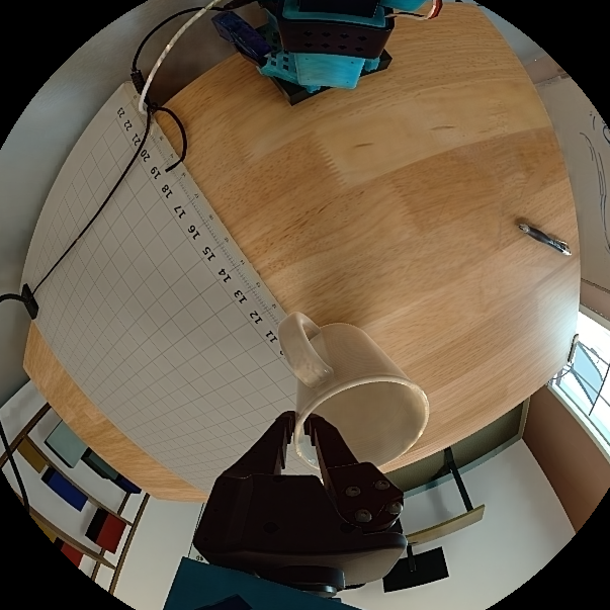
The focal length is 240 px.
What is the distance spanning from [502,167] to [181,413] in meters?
0.51

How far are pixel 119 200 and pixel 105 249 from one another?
0.06m

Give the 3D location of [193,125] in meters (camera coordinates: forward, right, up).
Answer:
(0.161, -0.103, 0.165)

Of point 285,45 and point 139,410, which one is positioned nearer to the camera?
point 285,45

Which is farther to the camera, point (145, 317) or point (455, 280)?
point (145, 317)

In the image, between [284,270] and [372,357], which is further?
[284,270]

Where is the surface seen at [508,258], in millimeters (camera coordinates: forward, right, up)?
(197, 226, 53)

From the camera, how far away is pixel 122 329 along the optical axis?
24.5cm

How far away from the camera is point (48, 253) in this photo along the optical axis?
0.671ft

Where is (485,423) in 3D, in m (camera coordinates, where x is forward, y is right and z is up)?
(0.303, 0.317, -0.208)

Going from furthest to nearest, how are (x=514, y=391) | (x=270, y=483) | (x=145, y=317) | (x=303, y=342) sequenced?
(x=514, y=391)
(x=145, y=317)
(x=303, y=342)
(x=270, y=483)

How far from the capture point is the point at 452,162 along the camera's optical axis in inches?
6.54

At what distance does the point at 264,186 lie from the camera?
0.610 feet

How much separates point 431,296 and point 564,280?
25.0cm

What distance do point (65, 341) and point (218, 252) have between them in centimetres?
35.7

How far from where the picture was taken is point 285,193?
7.40 inches

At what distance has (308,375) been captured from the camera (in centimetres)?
11.6

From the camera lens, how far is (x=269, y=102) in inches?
6.09

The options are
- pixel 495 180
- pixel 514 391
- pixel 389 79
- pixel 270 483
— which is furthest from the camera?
pixel 514 391

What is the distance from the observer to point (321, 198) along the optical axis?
18.9 centimetres

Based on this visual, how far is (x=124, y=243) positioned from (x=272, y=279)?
0.17 m

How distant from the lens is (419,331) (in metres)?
0.23

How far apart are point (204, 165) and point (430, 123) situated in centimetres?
20.8
